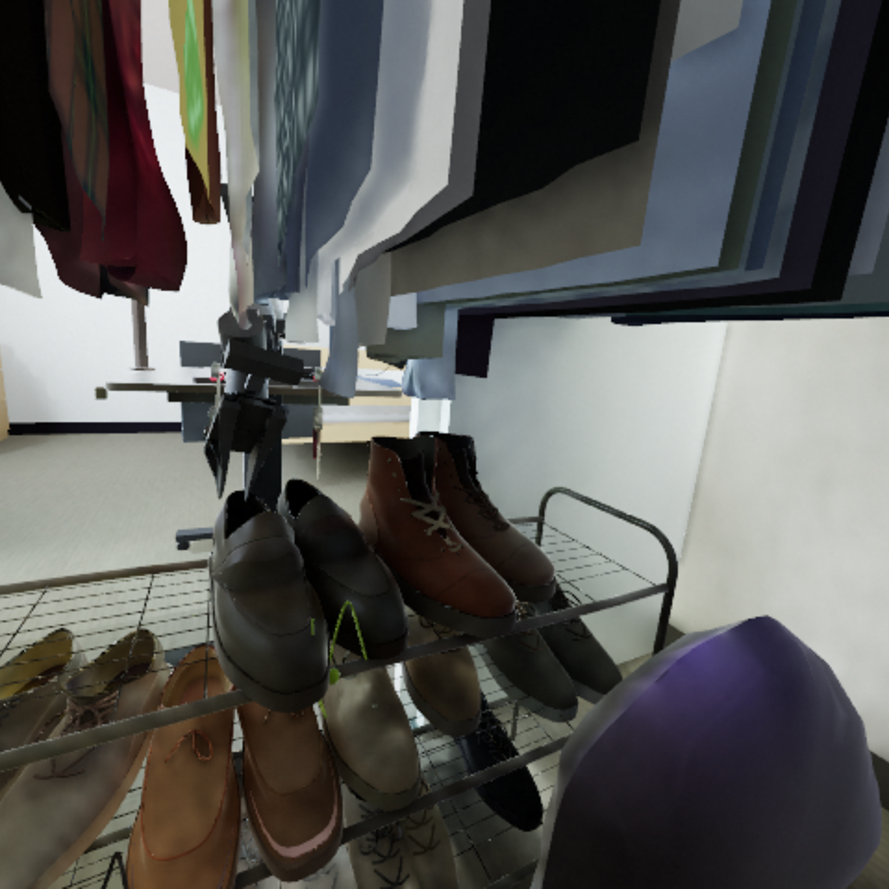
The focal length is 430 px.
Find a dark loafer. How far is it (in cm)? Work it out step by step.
Location: (256, 589)
Opposite edges: (211, 606), (317, 596)
Span in the image = √((317 − 211)² + (606 − 596)²) = 106 px
Physical span ≈ 11.0 cm
Distance from the camera = focal length × physical span ÷ span in the image = 430 × 11.0 ÷ 106 = 44.6 cm
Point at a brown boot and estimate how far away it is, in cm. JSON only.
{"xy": [395, 513], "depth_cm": 55.5}
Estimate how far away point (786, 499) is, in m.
1.014
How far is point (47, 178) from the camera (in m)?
0.372
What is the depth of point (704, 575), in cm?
119.1
